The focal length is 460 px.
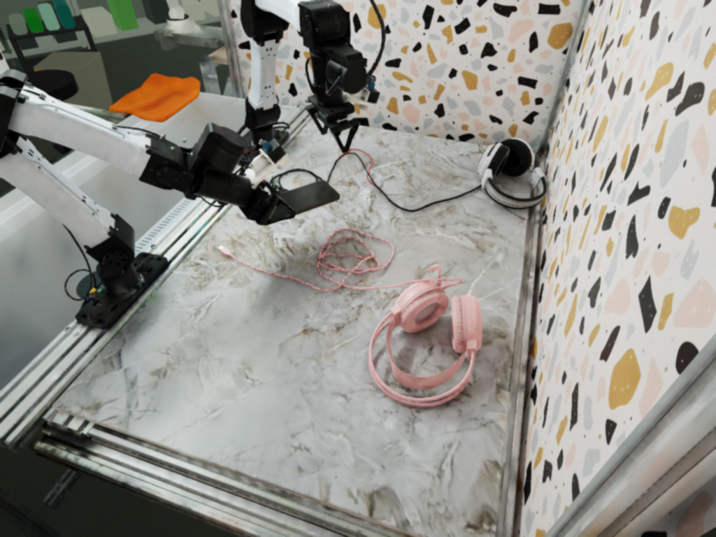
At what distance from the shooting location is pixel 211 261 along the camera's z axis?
1.002 metres

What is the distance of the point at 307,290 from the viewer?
94.0 centimetres

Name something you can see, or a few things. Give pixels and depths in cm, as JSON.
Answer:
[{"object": "orange cloth", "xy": [146, 99], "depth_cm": 159.2}, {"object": "pink cable", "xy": [227, 251], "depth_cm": 101.3}, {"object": "pink headphones", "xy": [427, 308], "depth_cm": 83.4}, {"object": "phone", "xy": [296, 198], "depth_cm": 97.6}]

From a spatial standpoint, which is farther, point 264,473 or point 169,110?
point 169,110

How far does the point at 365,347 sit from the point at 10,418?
0.579m

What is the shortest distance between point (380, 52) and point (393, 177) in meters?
0.355

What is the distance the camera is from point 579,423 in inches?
19.90

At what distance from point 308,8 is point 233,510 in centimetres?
84.6

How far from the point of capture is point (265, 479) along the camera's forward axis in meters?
0.665

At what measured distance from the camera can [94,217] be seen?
788mm

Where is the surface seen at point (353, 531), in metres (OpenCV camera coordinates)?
(-0.006, 0.357, 0.629)

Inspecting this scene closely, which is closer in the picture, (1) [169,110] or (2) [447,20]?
(2) [447,20]

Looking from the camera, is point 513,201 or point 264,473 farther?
point 513,201

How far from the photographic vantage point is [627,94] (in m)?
0.653

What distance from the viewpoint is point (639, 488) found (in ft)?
0.892

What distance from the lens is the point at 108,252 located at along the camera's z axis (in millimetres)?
819

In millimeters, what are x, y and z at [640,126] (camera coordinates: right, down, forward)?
(340, -170, 557)

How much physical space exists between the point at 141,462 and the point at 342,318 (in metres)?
0.405
